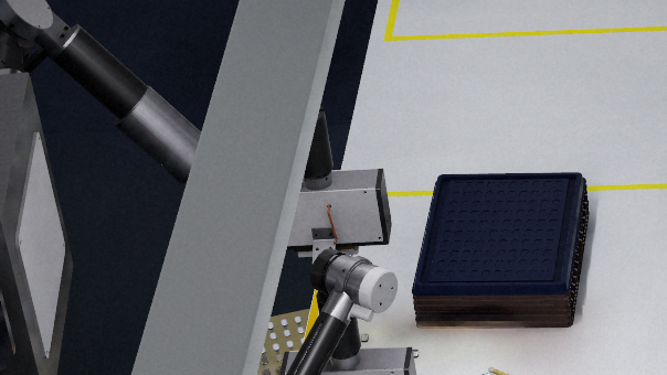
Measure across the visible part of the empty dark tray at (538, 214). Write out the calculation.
Actual size ~ 20.5 cm
Edge pixels: (424, 233), (578, 233)
Size in the image = 578 - 424 = 154 px
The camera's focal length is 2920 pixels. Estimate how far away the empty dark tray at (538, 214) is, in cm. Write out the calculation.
Depth = focal length * actual size / size in the image = 2920 * 20.5 / 154 = 388.7 cm
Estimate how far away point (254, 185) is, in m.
2.48
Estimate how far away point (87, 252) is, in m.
5.33
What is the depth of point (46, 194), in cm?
340.0
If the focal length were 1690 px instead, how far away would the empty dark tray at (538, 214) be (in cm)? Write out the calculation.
Depth = focal length * actual size / size in the image = 1690 * 20.5 / 154 = 225.0 cm
